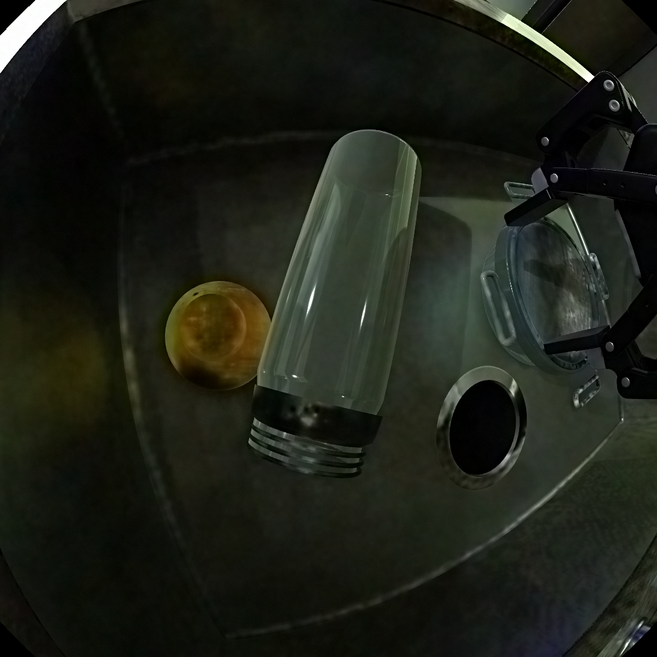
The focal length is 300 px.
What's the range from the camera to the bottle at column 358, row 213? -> 5.8 inches from the camera.
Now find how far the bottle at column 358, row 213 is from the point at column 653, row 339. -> I'd say 15.8 inches.
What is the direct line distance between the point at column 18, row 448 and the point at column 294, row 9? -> I'd say 9.6 inches.
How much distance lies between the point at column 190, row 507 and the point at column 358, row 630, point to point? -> The distance is about 5.8 inches.
